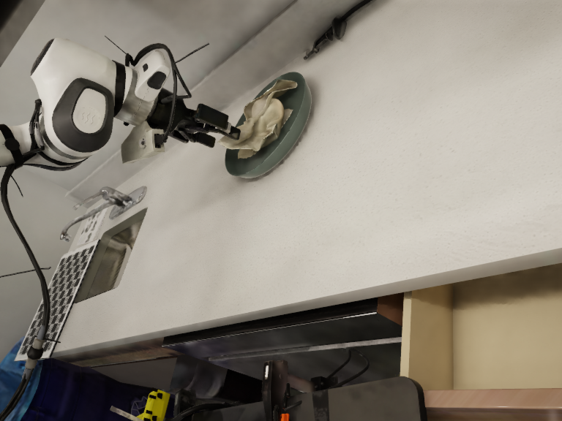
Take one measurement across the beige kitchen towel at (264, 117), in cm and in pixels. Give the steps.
Physical size ≈ 18.7 cm
Endpoints: (238, 151), (293, 81)
Size in the image = √((293 − 238)² + (151 − 81)²) = 89 px
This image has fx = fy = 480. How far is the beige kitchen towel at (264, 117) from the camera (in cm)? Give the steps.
Depth = focal length × physical size ÷ size in the image = 480 × 18.7 ÷ 89 = 100.9 cm
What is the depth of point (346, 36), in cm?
96.4
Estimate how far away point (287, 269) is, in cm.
74.1
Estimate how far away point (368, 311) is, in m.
0.656
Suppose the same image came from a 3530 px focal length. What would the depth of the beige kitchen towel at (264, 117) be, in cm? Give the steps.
Depth = focal length × physical size ÷ size in the image = 3530 × 18.7 ÷ 89 = 741.7 cm
